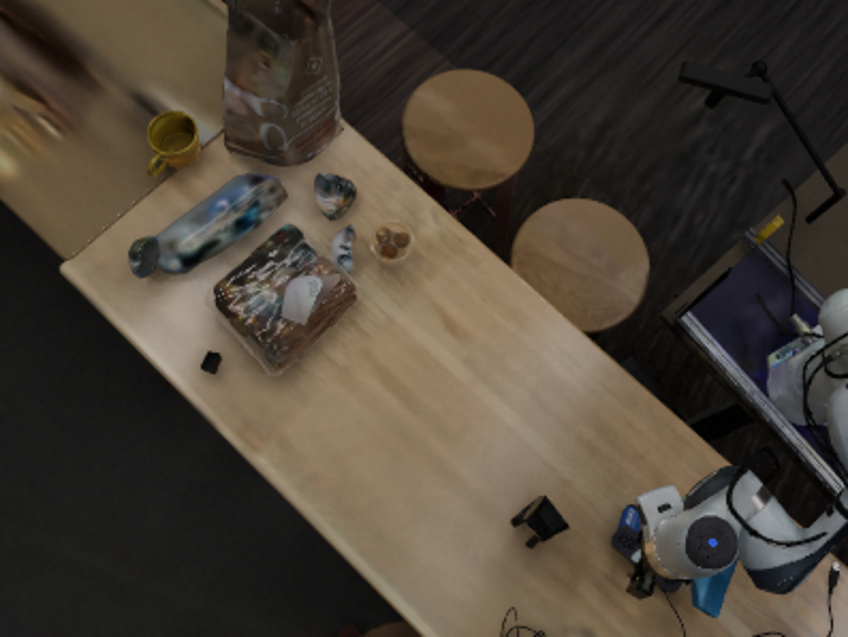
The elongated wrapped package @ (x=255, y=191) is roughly 0.1 meters across.
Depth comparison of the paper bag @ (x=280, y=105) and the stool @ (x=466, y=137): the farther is the stool.
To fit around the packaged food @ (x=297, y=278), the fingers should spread 0.2 meters.
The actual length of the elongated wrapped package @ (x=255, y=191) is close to 0.3 meters.
